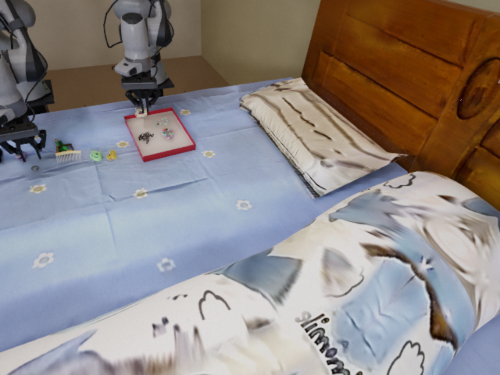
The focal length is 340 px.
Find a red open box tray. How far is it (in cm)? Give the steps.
Pixel: (140, 125)
Endpoints: (132, 139), (185, 126)
Size in pixels = sqrt((185 - 132)**2 + (139 - 126)**2) = 55 px
Physical size ~ 22.2 cm
Depth = focal length * physical size / size in pixels = 340 * 22.2 / 55 = 137.2 cm
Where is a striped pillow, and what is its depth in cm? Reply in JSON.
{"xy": [301, 130], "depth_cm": 138.2}
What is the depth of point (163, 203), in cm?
112.1
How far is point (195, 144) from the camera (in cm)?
133.5
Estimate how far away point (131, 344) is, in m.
0.597
